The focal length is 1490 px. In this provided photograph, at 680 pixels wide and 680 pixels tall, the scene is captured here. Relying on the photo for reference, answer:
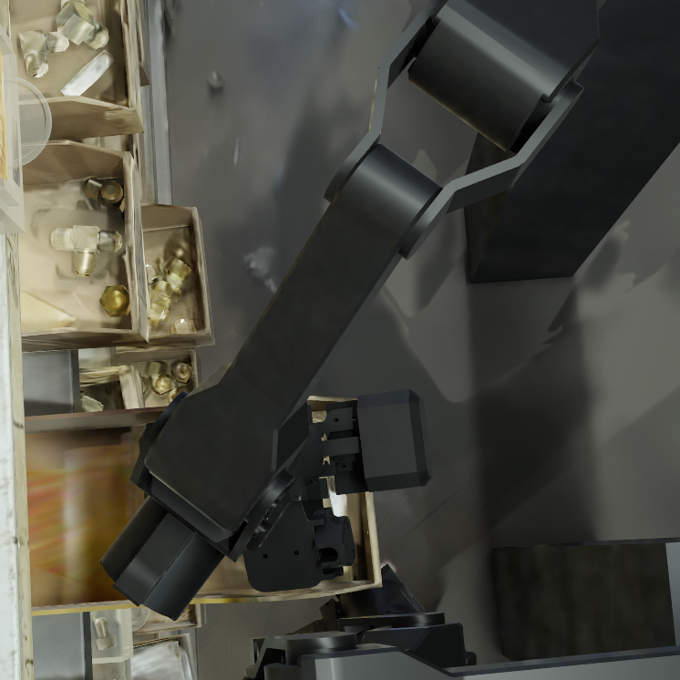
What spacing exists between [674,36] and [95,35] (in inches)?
16.64

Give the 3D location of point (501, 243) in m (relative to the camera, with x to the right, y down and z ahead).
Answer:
(0.194, -0.115, 1.795)

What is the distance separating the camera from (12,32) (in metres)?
1.110

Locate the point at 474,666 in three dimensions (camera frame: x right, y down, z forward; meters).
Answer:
(0.067, 0.162, 0.745)

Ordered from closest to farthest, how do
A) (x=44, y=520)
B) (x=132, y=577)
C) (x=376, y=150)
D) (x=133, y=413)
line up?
(x=376, y=150), (x=132, y=577), (x=133, y=413), (x=44, y=520)

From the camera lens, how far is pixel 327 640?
27.88 inches

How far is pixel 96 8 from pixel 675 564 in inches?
22.92

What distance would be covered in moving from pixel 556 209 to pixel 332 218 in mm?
965

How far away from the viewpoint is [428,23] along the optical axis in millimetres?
706

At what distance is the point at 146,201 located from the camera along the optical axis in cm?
148.6

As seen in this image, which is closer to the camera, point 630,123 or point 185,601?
point 185,601

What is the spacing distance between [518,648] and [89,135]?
945 mm

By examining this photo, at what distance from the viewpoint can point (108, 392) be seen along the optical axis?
49.97 inches

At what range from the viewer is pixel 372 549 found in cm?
101.3

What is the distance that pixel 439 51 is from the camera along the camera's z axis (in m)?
0.696

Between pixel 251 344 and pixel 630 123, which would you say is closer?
pixel 251 344

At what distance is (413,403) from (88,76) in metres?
0.368

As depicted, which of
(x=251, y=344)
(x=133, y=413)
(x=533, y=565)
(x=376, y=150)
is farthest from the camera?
(x=533, y=565)

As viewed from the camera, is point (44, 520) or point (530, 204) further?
point (530, 204)

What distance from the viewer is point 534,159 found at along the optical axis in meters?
1.409

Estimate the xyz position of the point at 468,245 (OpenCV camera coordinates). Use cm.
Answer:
(17.5, -12.8, 203.5)

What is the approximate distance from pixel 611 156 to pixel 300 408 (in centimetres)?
72.7

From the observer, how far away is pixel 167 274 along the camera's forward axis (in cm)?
149.0
